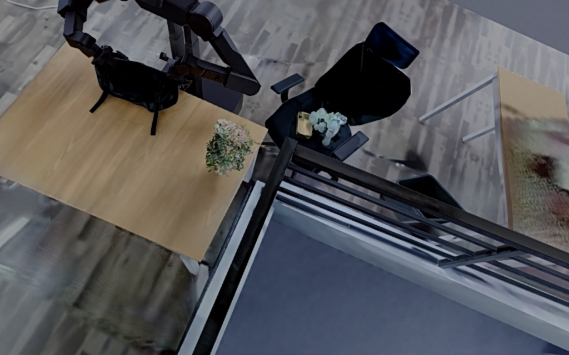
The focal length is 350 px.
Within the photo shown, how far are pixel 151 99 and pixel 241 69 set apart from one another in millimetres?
510

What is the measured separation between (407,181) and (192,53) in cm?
169.7

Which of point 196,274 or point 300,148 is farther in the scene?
point 196,274

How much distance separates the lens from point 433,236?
209.5 cm

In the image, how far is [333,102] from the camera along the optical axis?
8.034 feet

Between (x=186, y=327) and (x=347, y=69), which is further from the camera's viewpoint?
(x=347, y=69)

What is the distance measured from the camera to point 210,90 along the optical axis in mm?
2595

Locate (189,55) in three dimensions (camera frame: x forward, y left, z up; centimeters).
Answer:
(166.9, 44.7, 57.8)

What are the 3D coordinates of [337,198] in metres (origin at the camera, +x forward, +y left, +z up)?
(2.076, -0.312, -0.122)

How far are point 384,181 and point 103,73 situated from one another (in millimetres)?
1496

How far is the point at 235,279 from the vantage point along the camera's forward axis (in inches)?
55.73

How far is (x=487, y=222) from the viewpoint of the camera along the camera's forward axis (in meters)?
1.742

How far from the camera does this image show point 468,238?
1929mm

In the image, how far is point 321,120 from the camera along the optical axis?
2450 mm

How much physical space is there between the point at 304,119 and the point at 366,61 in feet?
1.782

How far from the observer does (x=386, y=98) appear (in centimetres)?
225.2

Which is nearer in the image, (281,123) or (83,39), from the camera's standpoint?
(83,39)
